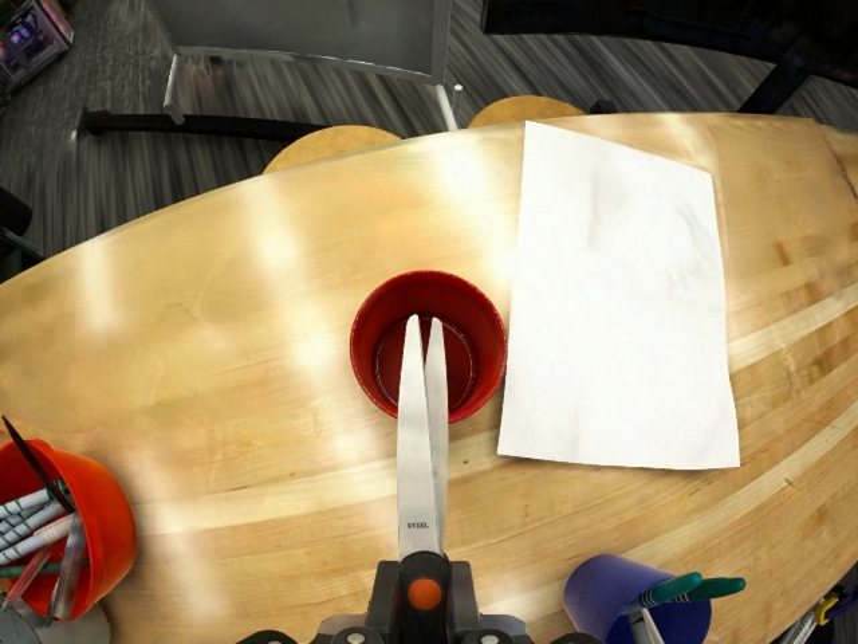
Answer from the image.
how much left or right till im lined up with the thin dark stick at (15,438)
286 millimetres left
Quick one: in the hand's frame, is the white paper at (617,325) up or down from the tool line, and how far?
86 millimetres up
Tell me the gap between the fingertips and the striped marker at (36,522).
approximately 328 millimetres
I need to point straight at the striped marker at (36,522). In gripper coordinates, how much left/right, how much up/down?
309 millimetres left, 71 millimetres down
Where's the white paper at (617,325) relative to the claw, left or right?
right
